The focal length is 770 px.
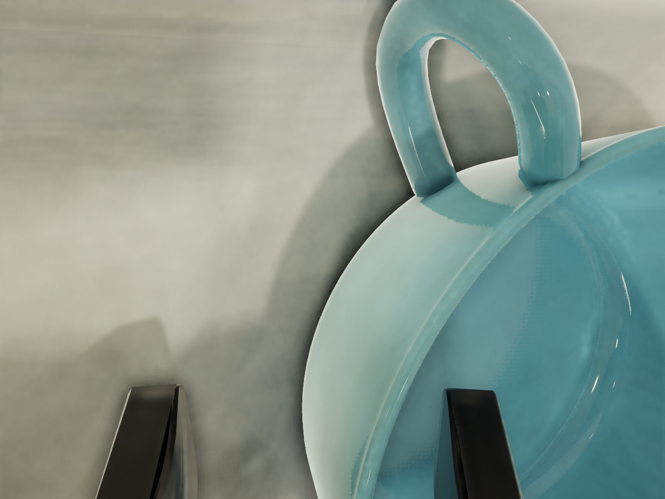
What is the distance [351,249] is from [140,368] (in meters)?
0.039

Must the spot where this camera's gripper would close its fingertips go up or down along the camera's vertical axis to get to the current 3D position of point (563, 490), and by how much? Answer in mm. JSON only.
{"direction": "down", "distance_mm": 25}

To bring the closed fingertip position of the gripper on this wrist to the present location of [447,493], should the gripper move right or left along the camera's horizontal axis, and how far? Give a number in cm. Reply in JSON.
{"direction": "right", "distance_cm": 1.7}

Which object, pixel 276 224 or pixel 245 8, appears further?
pixel 276 224

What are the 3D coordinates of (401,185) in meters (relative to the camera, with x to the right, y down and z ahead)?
(0.012, -0.011, 0.131)

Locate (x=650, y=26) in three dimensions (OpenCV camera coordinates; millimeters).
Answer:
(52, -36, 126)

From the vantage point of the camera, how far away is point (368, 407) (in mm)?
91

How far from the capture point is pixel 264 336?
0.415 ft

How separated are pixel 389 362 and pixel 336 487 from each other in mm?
19

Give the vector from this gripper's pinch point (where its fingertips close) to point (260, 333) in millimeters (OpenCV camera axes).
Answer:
(-9, -11, 18)

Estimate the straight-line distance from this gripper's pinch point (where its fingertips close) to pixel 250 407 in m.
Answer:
0.024

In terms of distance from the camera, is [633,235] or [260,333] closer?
[260,333]

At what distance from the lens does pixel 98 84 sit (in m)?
0.100

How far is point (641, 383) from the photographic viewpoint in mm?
159

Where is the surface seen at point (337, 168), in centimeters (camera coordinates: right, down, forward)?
(0.1, -1.3, 12.4)

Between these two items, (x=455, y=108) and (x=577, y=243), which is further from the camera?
(x=577, y=243)

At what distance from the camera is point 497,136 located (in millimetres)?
137

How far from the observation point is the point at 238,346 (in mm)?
125

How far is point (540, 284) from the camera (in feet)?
0.489

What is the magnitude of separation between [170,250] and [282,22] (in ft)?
0.122

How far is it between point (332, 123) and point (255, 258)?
0.024 metres

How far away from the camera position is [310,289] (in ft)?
0.420

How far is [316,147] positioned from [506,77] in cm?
4.3

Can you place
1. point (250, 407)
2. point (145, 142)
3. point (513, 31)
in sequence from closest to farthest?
1. point (513, 31)
2. point (145, 142)
3. point (250, 407)

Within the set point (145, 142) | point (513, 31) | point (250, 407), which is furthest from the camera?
point (250, 407)

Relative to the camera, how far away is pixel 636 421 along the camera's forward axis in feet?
0.520
